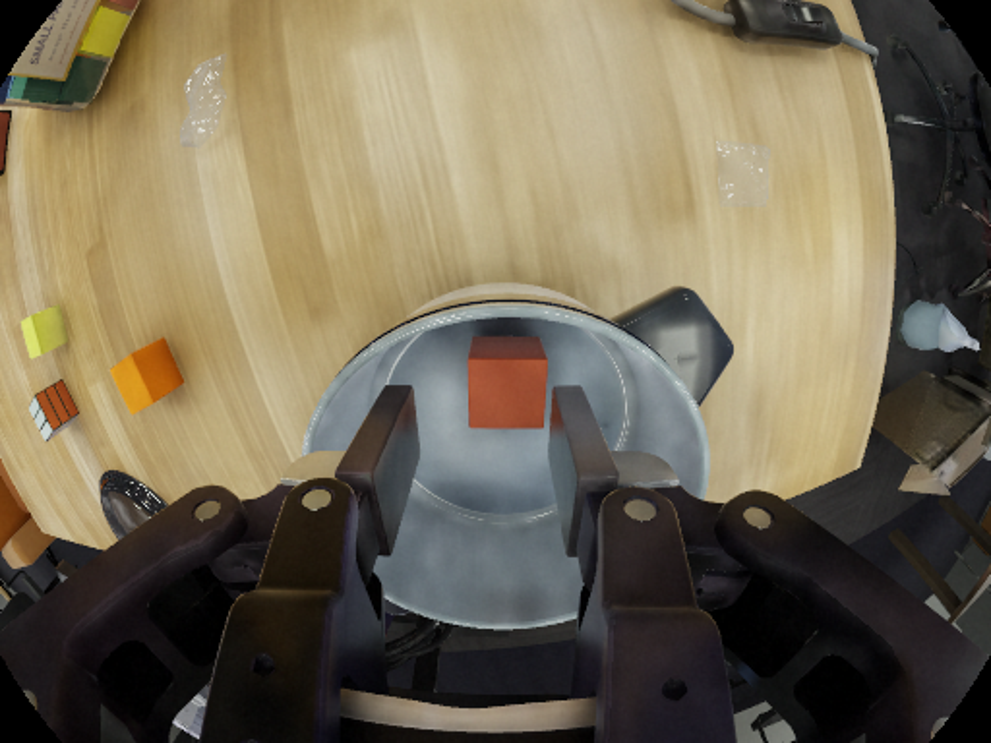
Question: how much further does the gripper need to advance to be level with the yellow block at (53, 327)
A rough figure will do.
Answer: approx. 2in

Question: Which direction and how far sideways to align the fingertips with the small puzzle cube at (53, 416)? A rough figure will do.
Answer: left 12in

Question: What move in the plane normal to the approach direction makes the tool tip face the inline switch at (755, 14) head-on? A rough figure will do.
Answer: right 4in / up 6in

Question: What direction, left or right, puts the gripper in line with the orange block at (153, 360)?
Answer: left

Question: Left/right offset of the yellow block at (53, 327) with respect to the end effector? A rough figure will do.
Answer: left 11in

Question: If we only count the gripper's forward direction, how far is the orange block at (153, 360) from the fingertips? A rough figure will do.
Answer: approx. 2in

